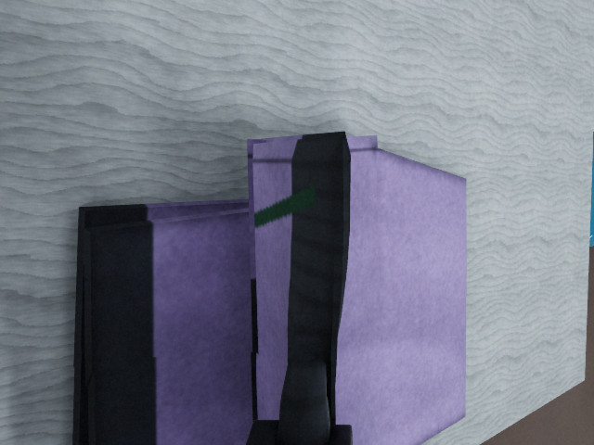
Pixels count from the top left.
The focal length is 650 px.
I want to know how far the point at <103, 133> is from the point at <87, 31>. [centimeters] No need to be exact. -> 3 cm
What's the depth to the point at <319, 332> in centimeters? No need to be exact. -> 16 cm
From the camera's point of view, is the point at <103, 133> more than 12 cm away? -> yes
